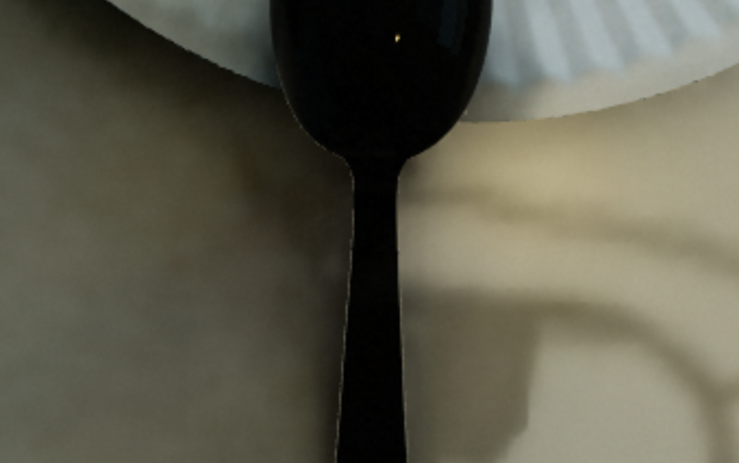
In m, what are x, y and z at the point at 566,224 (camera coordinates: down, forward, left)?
(-0.002, 0.141, -0.043)

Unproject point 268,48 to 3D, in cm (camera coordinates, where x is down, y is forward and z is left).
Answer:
(-3.4, 11.6, 1.9)

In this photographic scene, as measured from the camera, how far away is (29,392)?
14.6 cm

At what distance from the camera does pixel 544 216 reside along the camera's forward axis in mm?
141

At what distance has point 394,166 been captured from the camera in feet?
0.376

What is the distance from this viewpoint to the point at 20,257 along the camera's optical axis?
0.458ft

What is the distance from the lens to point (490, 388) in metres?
0.149

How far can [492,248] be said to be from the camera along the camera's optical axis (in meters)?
0.142

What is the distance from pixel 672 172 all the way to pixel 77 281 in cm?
13.4

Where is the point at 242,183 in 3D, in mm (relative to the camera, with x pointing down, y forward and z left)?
(-11, 137, 28)

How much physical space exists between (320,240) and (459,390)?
0.157ft

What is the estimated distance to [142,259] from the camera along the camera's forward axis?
14.0 cm

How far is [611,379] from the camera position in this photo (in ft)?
0.489

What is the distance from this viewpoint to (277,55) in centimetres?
11.0
